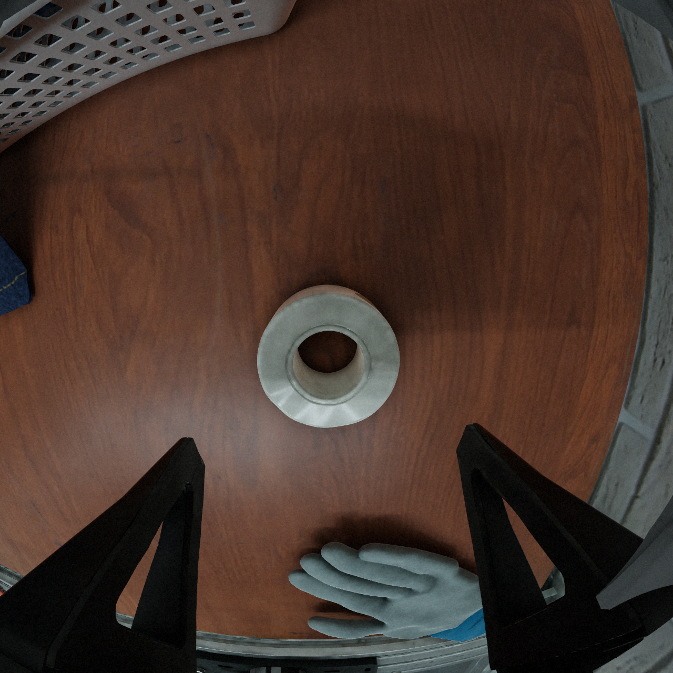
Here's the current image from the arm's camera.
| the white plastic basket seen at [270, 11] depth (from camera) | 86 millimetres |
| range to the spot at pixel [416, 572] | 179 millimetres |
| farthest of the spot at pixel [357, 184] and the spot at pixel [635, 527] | the spot at pixel [635, 527] |
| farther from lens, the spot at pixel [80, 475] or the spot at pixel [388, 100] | the spot at pixel [80, 475] |
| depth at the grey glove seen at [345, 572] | 166 millimetres |
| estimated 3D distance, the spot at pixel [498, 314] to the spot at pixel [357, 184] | 89 millimetres |
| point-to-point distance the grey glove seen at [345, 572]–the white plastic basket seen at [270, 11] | 270 millimetres |
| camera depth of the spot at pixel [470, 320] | 153 millimetres |
